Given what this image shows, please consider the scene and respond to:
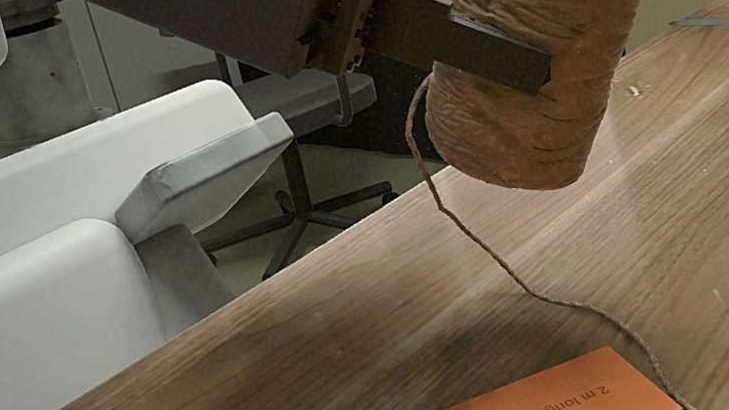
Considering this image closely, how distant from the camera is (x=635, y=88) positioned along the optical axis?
61.5 centimetres

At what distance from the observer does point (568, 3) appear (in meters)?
0.280

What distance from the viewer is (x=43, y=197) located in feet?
2.230

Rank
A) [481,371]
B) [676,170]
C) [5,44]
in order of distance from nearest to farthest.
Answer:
[481,371] < [676,170] < [5,44]

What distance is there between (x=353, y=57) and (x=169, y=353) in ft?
0.591

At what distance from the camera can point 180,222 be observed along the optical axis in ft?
2.471

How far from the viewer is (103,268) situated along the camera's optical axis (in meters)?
0.672

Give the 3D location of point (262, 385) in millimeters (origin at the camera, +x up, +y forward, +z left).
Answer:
(-73, 364, 41)

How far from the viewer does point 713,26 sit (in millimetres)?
727

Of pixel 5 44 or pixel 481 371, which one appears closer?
pixel 481 371

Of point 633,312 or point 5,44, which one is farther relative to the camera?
point 5,44

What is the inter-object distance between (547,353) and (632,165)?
0.189 meters

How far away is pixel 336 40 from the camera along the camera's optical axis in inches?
11.06

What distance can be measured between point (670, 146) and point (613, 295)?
0.171 metres

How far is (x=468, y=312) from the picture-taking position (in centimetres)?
38.0

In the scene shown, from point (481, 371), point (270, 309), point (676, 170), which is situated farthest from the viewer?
point (676, 170)

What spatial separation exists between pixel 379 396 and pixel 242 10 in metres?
0.156

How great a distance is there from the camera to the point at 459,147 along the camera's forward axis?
1.046ft

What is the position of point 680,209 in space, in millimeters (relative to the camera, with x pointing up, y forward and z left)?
(-3, 425, -160)

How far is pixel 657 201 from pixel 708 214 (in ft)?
0.101

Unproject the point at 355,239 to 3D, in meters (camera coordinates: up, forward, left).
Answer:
(-0.019, 0.475, 0.004)

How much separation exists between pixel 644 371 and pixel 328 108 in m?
1.943
